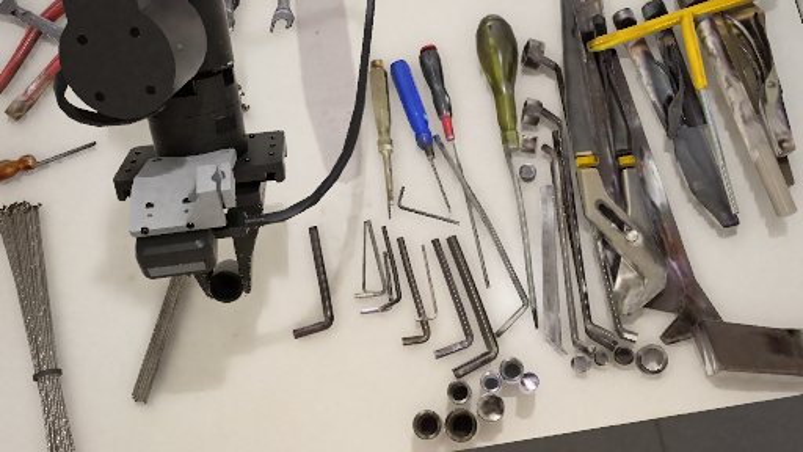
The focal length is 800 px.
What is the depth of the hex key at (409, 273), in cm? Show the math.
True size: about 6.6 cm
Endpoints: (399, 237), (422, 316)
Size in the image = sqrt((422 - 399)^2 + (316 - 237)^2) = 82 px
Depth = focal length * true size / size in the image = 800 * 6.6 / 82 = 64.4 cm
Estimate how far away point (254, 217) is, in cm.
45.0
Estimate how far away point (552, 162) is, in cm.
63.2
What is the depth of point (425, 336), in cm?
61.9
